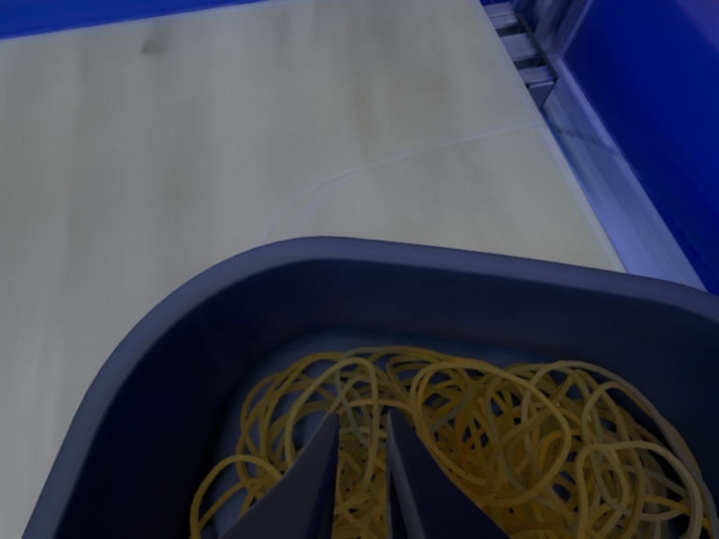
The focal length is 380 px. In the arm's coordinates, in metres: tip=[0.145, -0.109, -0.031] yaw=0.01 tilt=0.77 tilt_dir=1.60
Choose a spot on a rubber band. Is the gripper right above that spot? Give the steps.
Rubber band: pixel (326, 372)
Where the gripper would land: (362, 429)
Error right in the picture: about -0.013 m
Error up in the picture: about 0.017 m
Picture right, in the arm's axes = (cos(yaw), sin(yaw)) = (cos(0.01), sin(0.01)) = (1.000, 0.010)
Picture up, in the arm's axes = (-sin(yaw), cos(yaw)) = (-0.010, 1.000)
Move = error right * picture right + error up * picture up = -0.013 * (1.000, 0.010) + 0.017 * (-0.010, 1.000) = (-0.013, 0.017) m
Goal = tip + move = (0.145, -0.109) + (-0.013, 0.017) = (0.132, -0.092) m
Distance to move = sqrt((-0.013)^2 + 0.017^2) = 0.021 m
Lined up (within 0.02 m)? 0.021 >= 0.02, so no
